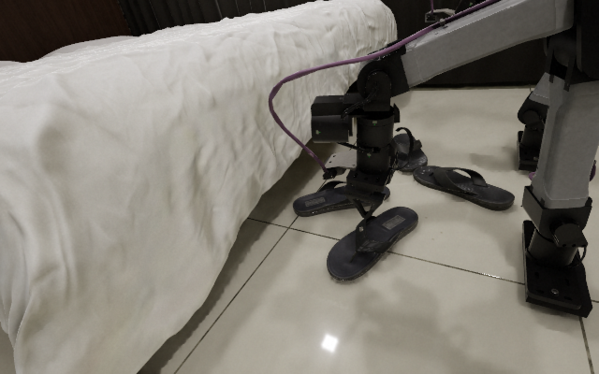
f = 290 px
the textured black flip flop located at (437, 176) overall length:
266 mm.
range the textured black flip flop located at (437, 176) to the smooth black flip flop located at (392, 222):
210 mm.
the smooth black flip flop located at (392, 222) width (real):
92 mm.
the textured black flip flop located at (437, 176) distance from lens:
821 mm.
